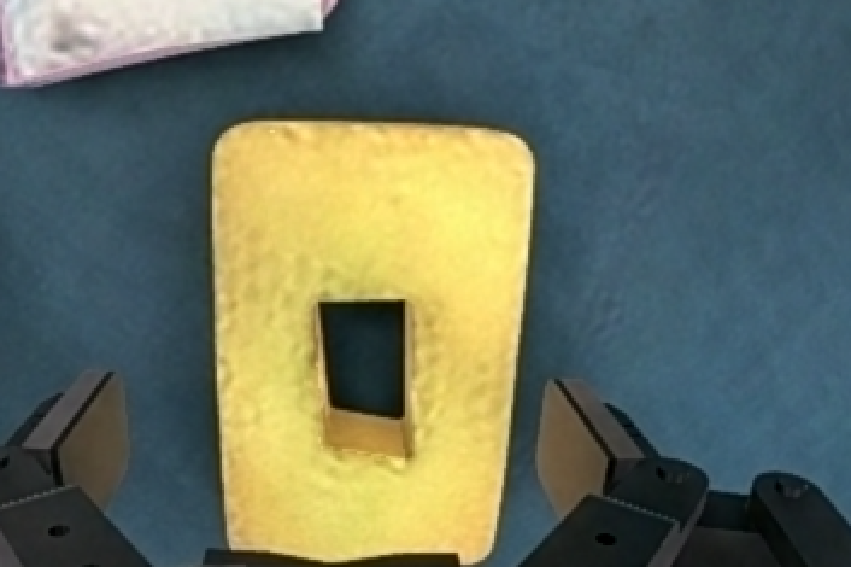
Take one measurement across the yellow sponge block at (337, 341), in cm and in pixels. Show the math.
Actual size: about 6.9 cm
Opposite edges: (214, 339), (518, 344)
Size in the image = sqrt((518 - 214)^2 + (344 - 339)^2) = 304 px
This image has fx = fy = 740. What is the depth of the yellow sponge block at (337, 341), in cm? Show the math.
Distance from the camera = focal length * actual size / size in the image = 740 * 6.9 / 304 = 16.8 cm
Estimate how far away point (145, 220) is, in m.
0.182
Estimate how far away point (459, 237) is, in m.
0.159
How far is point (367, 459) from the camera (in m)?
0.176
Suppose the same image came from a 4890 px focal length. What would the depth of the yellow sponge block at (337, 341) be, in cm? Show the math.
Distance from the camera = focal length * actual size / size in the image = 4890 * 6.9 / 304 = 111.0 cm
